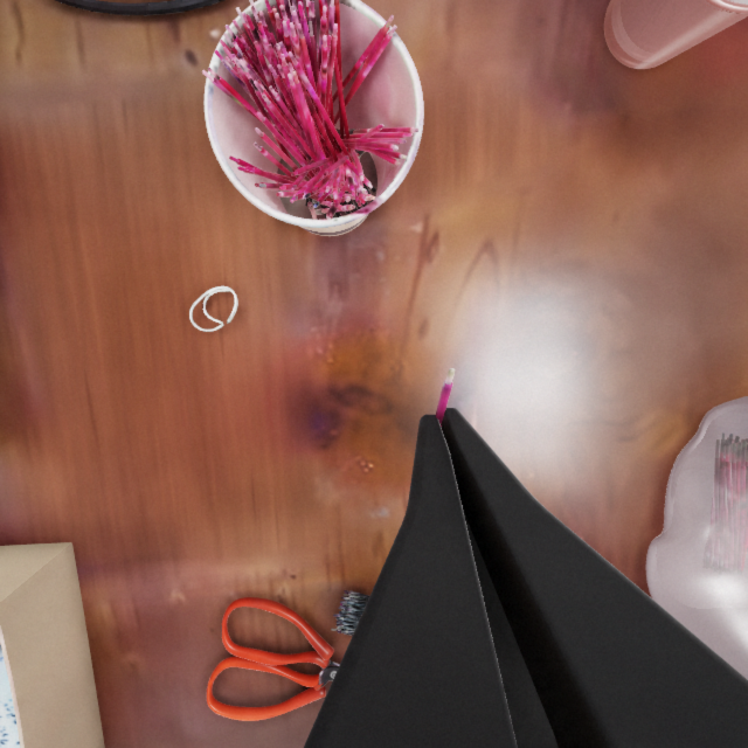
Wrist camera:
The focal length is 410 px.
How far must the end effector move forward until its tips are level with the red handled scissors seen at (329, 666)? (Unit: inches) approximately 0.6 inches
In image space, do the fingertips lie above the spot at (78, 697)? yes
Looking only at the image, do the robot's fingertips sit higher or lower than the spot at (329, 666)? higher
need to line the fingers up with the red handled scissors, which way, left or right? left
